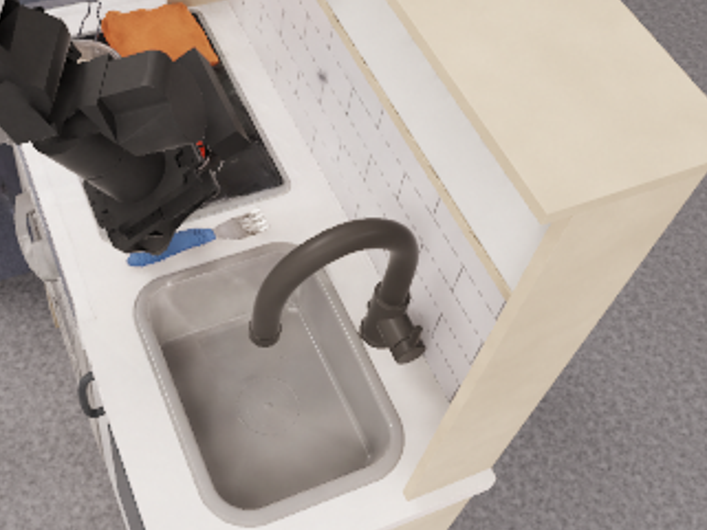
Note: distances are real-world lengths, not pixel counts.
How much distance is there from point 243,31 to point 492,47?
2.095 ft

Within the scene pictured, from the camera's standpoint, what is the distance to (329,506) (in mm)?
772

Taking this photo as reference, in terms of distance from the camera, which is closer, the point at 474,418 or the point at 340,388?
the point at 474,418

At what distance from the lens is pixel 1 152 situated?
50.87 inches

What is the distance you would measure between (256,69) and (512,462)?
80.1cm

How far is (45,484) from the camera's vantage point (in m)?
1.380

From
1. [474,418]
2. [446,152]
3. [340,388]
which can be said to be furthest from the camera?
[340,388]

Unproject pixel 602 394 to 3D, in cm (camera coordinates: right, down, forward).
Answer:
(40.5, 21.1, 160.9)

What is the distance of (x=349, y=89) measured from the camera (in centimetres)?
83.4

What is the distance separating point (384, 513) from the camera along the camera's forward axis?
0.777m

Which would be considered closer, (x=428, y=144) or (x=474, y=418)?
(x=428, y=144)

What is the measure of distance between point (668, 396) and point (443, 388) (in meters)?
0.905

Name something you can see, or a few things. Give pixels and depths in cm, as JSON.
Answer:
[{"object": "blue handled fork", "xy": [188, 240], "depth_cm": 86.8}]

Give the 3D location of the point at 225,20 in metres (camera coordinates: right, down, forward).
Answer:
(-0.146, -0.280, 1.056)

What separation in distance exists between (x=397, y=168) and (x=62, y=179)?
1.120 ft

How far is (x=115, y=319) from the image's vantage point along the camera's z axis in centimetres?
83.1

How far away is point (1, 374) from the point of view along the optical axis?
1.459 metres

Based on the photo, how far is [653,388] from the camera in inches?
64.22
